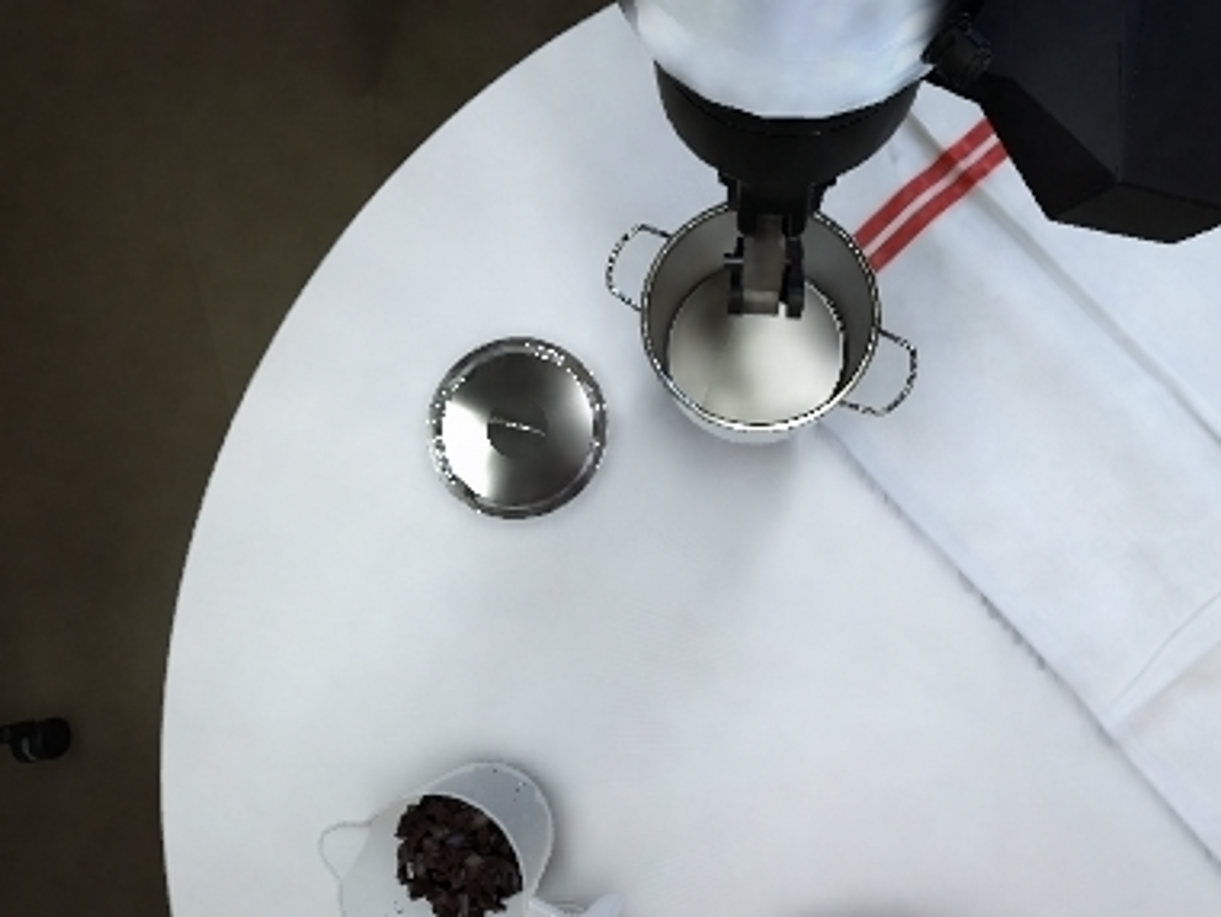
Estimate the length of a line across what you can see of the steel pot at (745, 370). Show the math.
Physical size ≈ 9.6 cm
Edge pixels: (656, 375), (871, 263)
Size in pixels = √((871 - 656)² + (375 - 263)²) = 242 px
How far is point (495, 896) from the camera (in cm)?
41.5
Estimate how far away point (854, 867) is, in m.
0.419
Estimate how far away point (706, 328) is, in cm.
40.4
